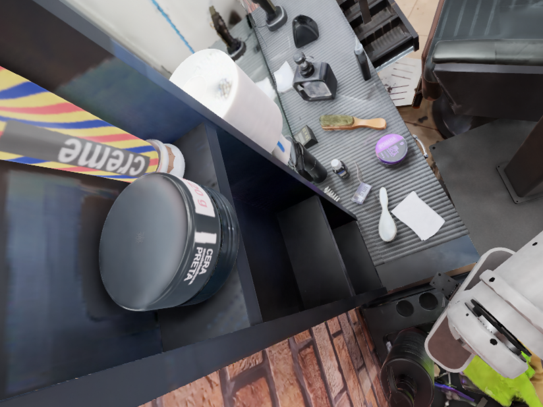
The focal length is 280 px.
**Question:** what is distance of the spot at (135, 53) to the camera
Tell me briefly.
**Answer:** The spot at (135, 53) is at a depth of 34.2 centimeters.

**Question:** what is distance of the black wax jar at (148, 220) to the camera
Use a full sentence.
**Answer:** The black wax jar at (148, 220) is at a depth of 18.4 centimeters.

**Question:** what is distance of the spot at (505, 60) to the camera
Tell me briefly.
**Answer:** The spot at (505, 60) is at a depth of 77.6 centimeters.

**Question:** what is distance of the spot at (408, 377) to the camera
Tell me briefly.
**Answer:** The spot at (408, 377) is at a depth of 41.7 centimeters.

**Question:** what is distance of the spot at (3, 367) to the camera
Tell me briefly.
**Answer:** The spot at (3, 367) is at a depth of 14.4 centimeters.

**Question:** what is distance of the spot at (537, 129) to the camera
Tell me briefly.
**Answer:** The spot at (537, 129) is at a depth of 74.9 centimeters.

**Question:** Which of the spot at (399, 132) and the spot at (288, 91) is at the front, depth-wise? Use a full sentence.
**Answer:** From the camera's viewpoint, the closer of the spot at (399, 132) and the spot at (288, 91) is the spot at (399, 132).

